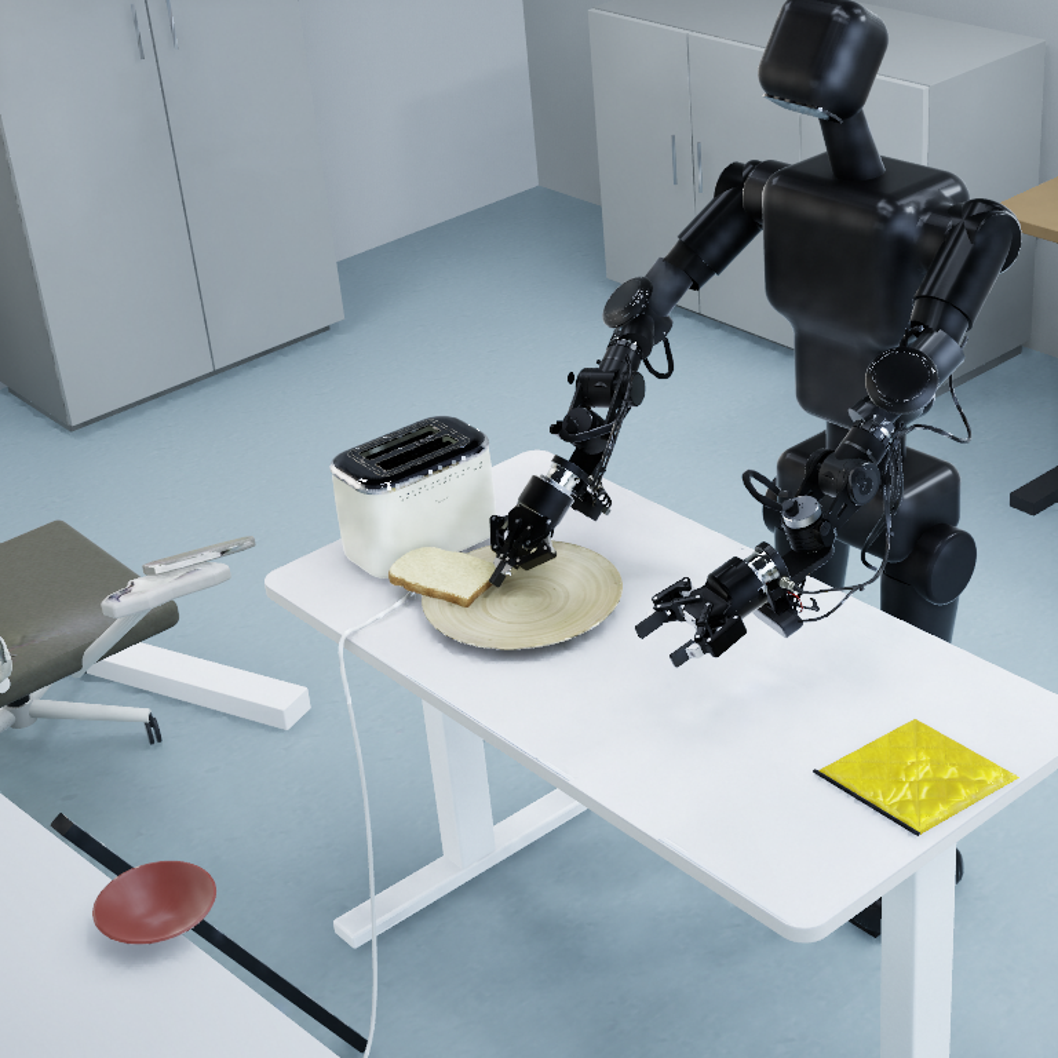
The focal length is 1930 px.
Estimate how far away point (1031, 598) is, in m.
4.13
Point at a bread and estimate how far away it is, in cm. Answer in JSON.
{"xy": [473, 580], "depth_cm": 292.8}
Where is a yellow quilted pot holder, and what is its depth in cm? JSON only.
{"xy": [903, 790], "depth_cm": 244.7}
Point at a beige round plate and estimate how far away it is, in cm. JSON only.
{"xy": [582, 598], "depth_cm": 289.7}
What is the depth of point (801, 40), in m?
2.65
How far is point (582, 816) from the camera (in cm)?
363.0
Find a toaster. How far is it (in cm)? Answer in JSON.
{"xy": [402, 504], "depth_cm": 294.9}
